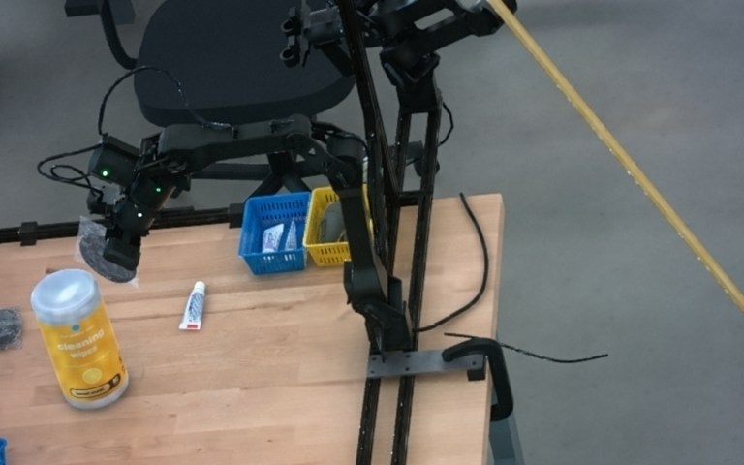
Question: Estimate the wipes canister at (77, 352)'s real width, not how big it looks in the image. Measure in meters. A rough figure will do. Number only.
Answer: 0.1

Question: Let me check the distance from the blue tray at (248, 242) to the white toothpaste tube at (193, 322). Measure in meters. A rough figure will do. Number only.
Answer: 0.2

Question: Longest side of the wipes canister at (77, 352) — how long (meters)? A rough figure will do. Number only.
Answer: 0.2

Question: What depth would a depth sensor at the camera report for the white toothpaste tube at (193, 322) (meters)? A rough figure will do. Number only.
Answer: 4.4

